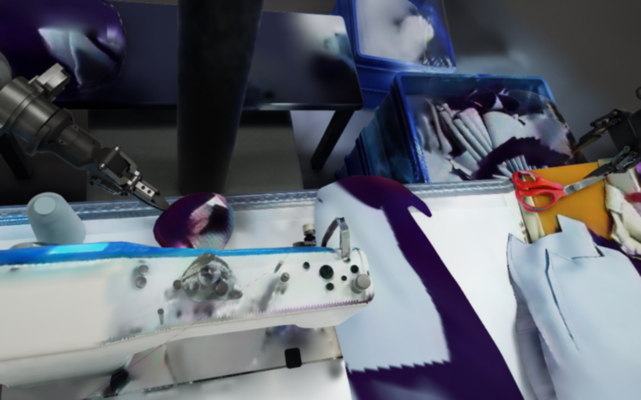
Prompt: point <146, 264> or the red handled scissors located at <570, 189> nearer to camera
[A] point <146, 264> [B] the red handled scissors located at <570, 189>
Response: [A]

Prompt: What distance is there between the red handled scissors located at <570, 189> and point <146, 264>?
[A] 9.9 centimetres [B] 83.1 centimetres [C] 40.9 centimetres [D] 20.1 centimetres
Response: [B]

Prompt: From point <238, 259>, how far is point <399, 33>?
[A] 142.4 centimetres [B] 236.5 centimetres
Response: [A]

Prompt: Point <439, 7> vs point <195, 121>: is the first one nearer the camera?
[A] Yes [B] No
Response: [B]

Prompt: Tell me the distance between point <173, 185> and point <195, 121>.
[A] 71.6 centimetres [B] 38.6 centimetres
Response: [B]

